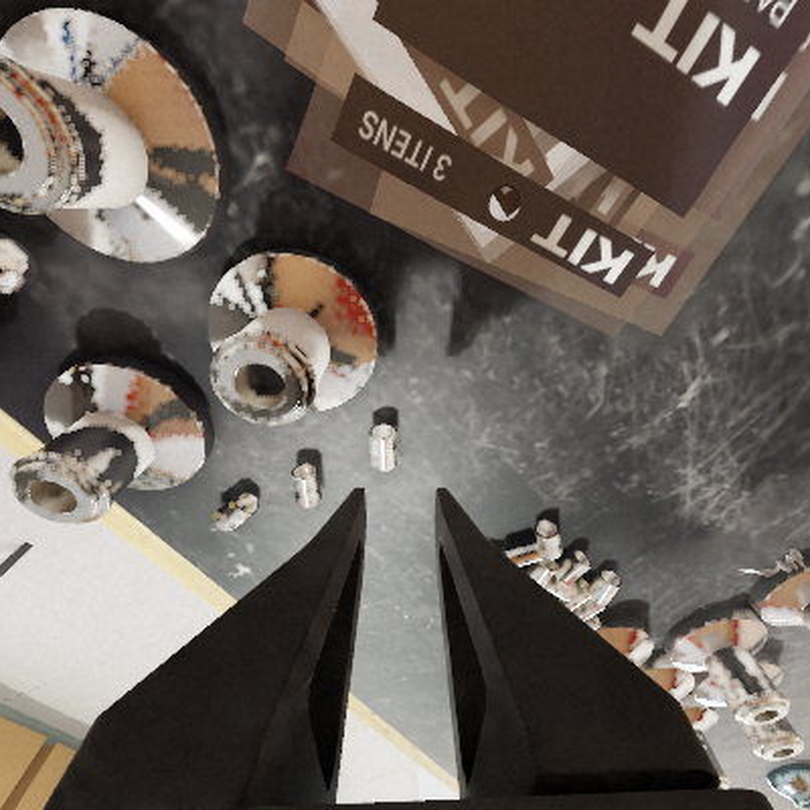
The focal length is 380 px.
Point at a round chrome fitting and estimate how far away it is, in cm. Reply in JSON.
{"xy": [98, 416], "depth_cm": 13.0}
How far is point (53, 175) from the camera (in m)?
0.076
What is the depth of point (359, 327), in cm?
12.5
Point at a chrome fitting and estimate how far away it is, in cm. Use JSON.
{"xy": [325, 325], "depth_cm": 12.1}
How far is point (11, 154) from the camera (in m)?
0.082
